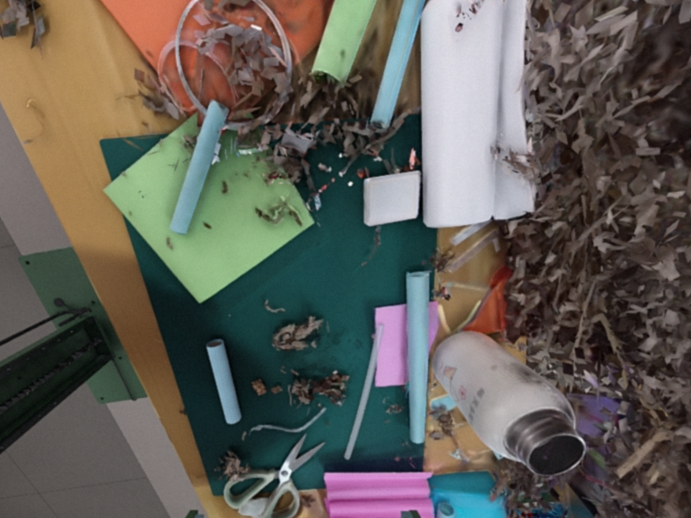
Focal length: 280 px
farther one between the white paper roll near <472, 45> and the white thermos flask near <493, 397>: the white thermos flask
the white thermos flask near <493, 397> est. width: 2.9 in
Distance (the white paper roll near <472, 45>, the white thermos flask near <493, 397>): 10.2 in
